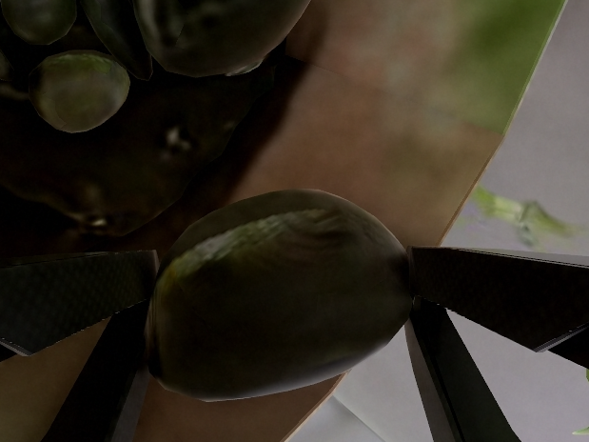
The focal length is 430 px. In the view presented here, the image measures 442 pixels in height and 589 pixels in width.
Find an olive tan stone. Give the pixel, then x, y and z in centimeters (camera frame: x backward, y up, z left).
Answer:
(71, 83), at (-9.2, 3.0, 4.8)

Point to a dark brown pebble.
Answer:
[246,330]

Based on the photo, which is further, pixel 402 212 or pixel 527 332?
pixel 402 212

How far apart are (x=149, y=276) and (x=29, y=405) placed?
50 mm

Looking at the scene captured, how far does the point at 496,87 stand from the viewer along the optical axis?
0.11m

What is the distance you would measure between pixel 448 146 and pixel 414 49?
0.03 metres

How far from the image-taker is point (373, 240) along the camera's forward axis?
0.08 meters

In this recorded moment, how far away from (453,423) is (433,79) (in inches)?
3.54

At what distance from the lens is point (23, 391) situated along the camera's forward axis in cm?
9.7

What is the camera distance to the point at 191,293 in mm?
67

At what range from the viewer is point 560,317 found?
40 millimetres

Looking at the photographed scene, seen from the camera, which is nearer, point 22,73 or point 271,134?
point 22,73

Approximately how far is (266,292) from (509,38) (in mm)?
89

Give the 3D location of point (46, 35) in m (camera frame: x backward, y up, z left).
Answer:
(-0.087, 0.038, 0.051)

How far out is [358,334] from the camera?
0.07 m

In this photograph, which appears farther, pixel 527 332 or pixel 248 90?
pixel 248 90

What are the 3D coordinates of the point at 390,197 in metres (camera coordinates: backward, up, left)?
(-0.123, 0.007, -0.027)

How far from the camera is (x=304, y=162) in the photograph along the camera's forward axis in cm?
13.9

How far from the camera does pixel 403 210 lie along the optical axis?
0.12 m
